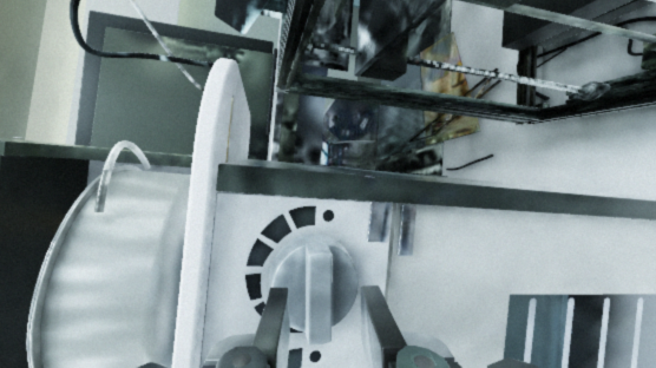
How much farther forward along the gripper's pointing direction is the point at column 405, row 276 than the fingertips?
4.1 cm
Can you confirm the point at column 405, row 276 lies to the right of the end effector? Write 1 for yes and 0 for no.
1
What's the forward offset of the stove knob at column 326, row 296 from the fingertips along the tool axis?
0.7 cm
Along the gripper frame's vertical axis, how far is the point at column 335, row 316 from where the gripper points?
1.2 cm down
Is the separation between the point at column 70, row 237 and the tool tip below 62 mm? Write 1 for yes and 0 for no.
0
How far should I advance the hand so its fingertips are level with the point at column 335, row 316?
1.8 cm
